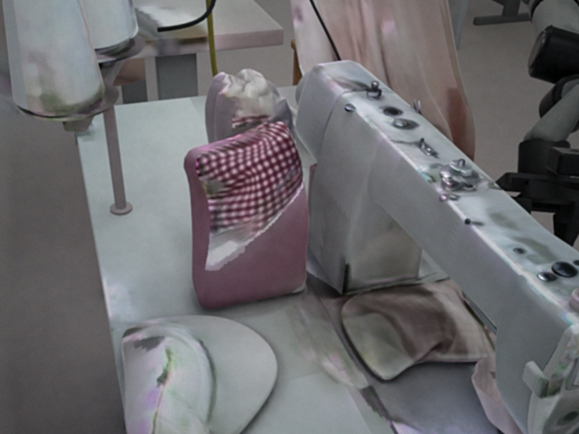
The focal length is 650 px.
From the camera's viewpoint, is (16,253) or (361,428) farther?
(16,253)

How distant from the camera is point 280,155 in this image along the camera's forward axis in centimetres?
68.9

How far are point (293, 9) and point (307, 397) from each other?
739 mm

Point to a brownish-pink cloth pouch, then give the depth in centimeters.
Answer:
[430,309], 74.0 centimeters

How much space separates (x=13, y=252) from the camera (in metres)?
2.093

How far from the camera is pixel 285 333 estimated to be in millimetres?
742

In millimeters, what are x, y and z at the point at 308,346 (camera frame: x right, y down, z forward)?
(22, 144, 726)

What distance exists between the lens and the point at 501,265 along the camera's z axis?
1.706ft

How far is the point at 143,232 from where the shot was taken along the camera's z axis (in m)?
0.891

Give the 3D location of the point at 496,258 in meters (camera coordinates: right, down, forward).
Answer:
(0.166, 0.033, 0.525)

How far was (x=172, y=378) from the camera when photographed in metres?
0.588

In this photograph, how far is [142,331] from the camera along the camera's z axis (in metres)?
0.685

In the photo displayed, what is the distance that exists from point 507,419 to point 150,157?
68.6 cm

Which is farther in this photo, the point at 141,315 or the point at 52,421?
the point at 52,421

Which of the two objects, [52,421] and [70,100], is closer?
[70,100]

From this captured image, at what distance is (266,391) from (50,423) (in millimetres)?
1110

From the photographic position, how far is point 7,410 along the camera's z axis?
158.5 cm

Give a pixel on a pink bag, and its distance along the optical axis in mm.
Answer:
[267, 248], 734 mm

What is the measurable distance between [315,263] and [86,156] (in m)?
0.450
